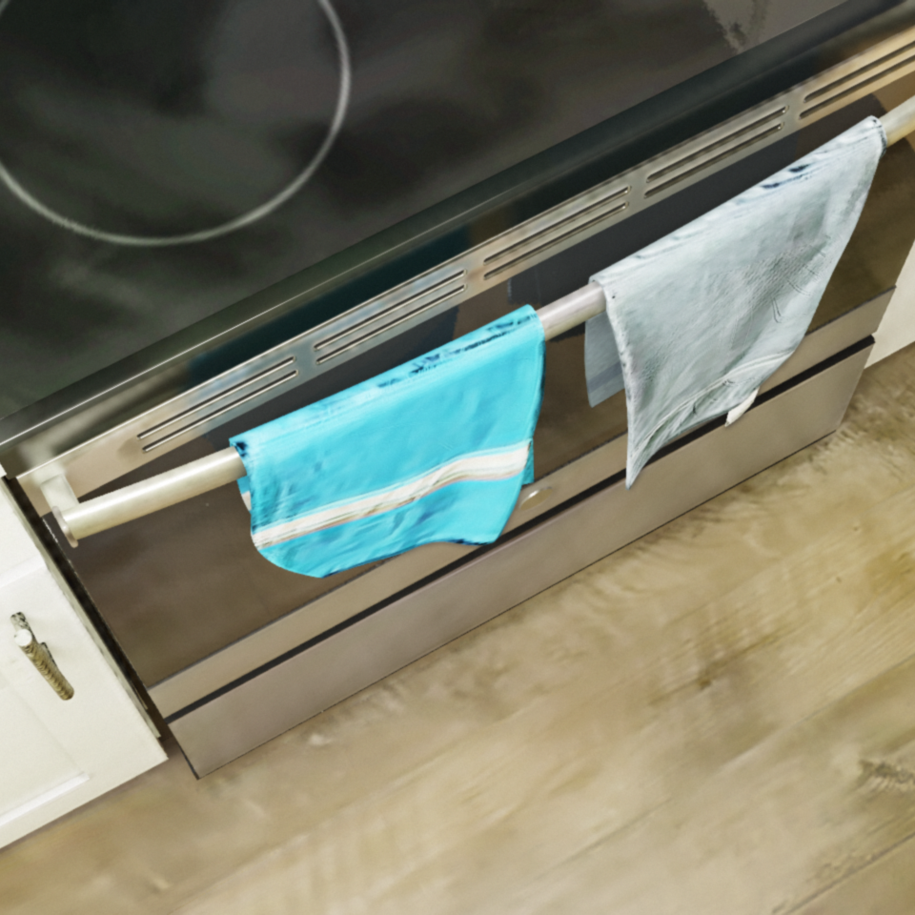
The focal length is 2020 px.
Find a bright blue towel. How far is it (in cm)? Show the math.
Pixel: (417, 416)
Edge pixels: (252, 539), (540, 409)
Span in pixels = √((540 − 252)² + (539 − 409)²) = 316 px
Physical span ≈ 20.7 cm
Depth = focal length × physical span / span in pixels = 2020 × 20.7 / 316 = 132.3 cm
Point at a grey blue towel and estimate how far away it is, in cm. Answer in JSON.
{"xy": [772, 240], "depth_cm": 132.8}
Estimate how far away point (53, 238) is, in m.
1.193
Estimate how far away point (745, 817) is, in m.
2.001
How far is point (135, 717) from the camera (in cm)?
172.2
